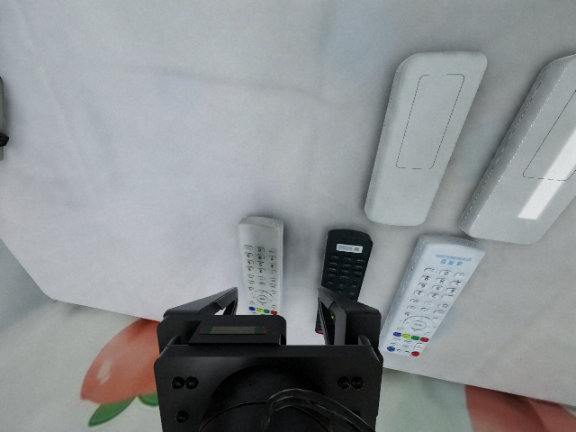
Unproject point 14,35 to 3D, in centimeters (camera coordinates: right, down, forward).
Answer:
(-25.4, -16.8, 18.0)

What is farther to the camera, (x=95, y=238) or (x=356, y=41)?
(x=95, y=238)

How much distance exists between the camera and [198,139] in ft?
0.635

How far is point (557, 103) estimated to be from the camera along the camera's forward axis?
0.123 m

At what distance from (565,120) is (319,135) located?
160mm

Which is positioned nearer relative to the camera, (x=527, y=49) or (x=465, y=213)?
(x=527, y=49)

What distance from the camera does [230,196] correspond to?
21.7cm

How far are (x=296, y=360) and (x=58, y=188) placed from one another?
0.367 meters

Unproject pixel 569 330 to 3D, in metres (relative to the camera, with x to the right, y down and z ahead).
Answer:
(0.318, 0.130, 0.219)

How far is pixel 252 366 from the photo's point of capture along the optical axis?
86 millimetres

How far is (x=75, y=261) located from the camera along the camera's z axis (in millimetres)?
327

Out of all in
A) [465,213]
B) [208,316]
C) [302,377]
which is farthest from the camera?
[465,213]

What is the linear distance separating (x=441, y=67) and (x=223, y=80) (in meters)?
0.160

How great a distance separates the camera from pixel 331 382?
0.088m

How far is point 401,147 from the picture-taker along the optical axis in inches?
5.71

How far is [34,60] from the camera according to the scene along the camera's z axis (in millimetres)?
187

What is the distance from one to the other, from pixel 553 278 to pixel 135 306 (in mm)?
583

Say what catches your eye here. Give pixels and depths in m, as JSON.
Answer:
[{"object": "black remote", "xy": [337, 274], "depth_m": 0.218}, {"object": "long white remote", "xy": [426, 275], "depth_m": 0.194}]
